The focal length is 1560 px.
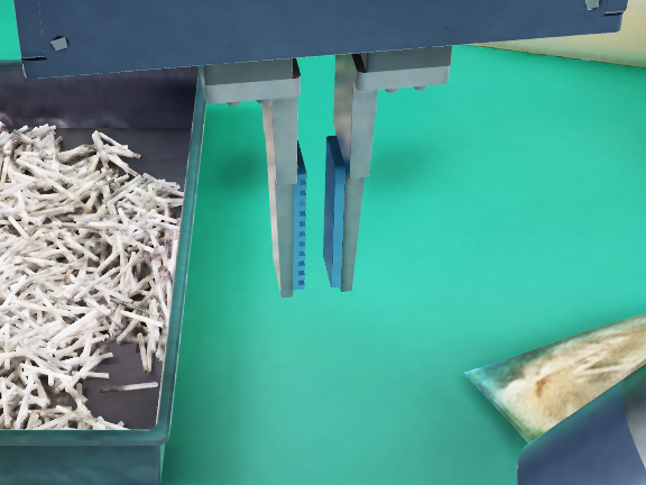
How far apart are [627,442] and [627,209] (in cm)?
46.3

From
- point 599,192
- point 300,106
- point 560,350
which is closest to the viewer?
point 560,350

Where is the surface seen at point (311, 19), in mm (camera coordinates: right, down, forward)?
(-3, -57, 402)

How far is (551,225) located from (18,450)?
27.8cm

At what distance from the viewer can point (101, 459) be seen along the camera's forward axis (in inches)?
23.99

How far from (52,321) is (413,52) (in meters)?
0.322

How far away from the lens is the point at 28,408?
65.5 cm

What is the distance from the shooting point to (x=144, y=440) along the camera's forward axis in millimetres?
593

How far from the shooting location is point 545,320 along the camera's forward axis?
2.274 feet

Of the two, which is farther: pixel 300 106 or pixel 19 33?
pixel 300 106

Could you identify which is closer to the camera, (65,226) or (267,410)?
(267,410)

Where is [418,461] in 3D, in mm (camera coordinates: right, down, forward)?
(39, 90, 635)

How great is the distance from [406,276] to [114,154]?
0.164 metres

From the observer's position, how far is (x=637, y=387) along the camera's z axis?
0.305 meters

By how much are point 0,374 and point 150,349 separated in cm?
6.5

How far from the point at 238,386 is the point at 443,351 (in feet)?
0.299

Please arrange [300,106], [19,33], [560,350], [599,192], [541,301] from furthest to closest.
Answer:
[300,106] > [599,192] > [541,301] > [560,350] > [19,33]

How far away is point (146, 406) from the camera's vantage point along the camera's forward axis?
2.150ft

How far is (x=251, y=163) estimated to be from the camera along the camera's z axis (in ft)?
2.542

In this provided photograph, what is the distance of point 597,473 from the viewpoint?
296mm

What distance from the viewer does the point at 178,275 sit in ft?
2.158

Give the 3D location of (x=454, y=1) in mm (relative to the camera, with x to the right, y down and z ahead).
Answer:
(34, -63, 406)

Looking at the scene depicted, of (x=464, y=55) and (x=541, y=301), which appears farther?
(x=464, y=55)
